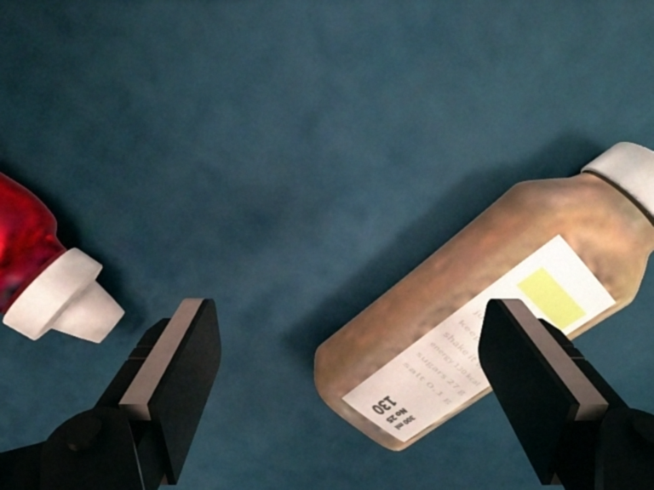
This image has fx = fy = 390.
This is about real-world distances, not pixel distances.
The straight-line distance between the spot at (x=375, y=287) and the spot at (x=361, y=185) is 53 mm.
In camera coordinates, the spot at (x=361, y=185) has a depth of 173 mm.
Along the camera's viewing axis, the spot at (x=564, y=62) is 152 mm out.
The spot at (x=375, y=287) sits 195 mm from the camera.
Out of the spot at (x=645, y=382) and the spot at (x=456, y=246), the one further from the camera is the spot at (x=645, y=382).
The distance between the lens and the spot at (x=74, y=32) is 147 mm.
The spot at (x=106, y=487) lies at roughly 54 mm from the camera.
